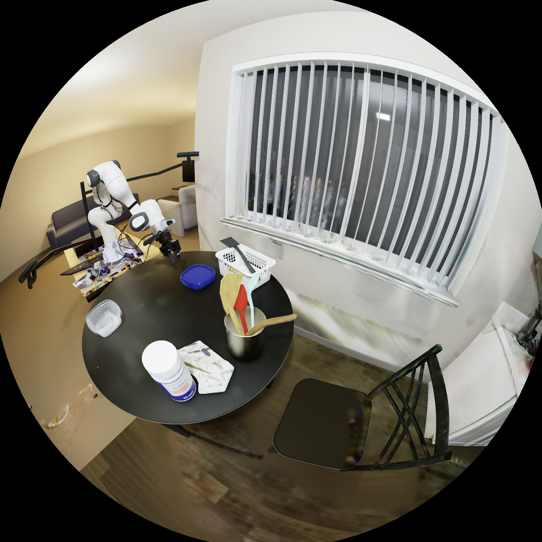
| camera-to-white patterned cloth at (213, 371) distance | 55.6 centimeters |
| greater camera distance (the blue-lidded container at (190, 275), the point at (126, 395)) | the blue-lidded container at (190, 275) |
| camera-to-point at (193, 276) distance | 96.9 centimeters |
| the point at (432, 195) depth value | 74.8 centimeters |
